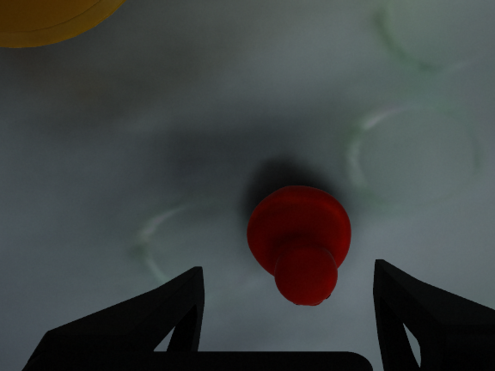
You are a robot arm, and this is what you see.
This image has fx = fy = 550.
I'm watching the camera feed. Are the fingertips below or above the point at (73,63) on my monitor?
Below
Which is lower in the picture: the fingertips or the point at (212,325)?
The point at (212,325)
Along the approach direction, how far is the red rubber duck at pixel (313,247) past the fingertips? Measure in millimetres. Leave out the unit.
47
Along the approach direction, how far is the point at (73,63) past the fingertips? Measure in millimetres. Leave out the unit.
74
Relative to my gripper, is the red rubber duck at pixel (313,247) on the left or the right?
right
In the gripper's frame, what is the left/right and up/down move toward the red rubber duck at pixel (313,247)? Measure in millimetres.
right by 10, down by 15
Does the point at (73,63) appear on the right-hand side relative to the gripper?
No
